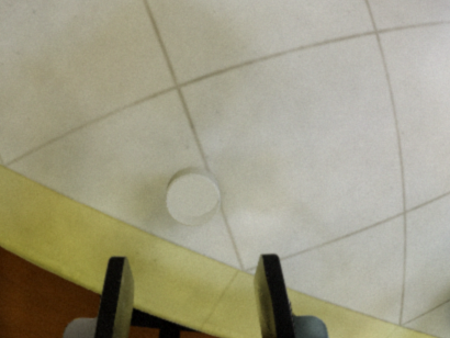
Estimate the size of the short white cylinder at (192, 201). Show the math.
Physical size ≈ 2.9 cm
Endpoints: (192, 166), (192, 225)
Size in pixels = 225 - 166 = 59 px
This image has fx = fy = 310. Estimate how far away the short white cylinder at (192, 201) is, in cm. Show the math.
Distance = focal length × physical size / size in pixels = 310 × 2.9 / 59 = 15.2 cm
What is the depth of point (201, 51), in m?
0.131
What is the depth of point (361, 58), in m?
0.129
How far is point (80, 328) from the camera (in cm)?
9.2
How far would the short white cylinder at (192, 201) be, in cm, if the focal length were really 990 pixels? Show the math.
Distance = focal length × physical size / size in pixels = 990 × 2.9 / 59 = 48.7 cm
